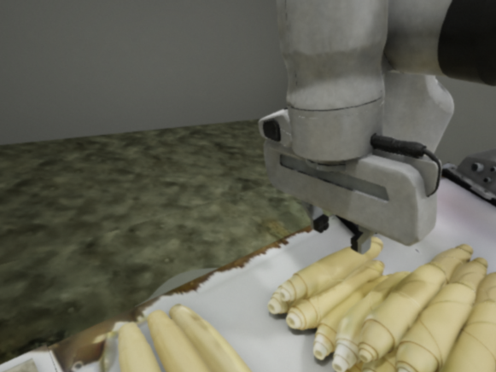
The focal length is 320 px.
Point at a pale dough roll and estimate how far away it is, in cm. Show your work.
Location: (341, 259)
Edge pixels: (324, 256), (338, 283)
Apparent size = √((338 − 324)² + (283 − 256)²) = 30 px
Actual size ≈ 3.6 cm
Depth = focal length × actual size / apparent size = 320 × 3.6 / 30 = 38.4 cm
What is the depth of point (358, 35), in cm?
22.9
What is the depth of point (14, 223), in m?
1.649
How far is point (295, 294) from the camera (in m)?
0.344
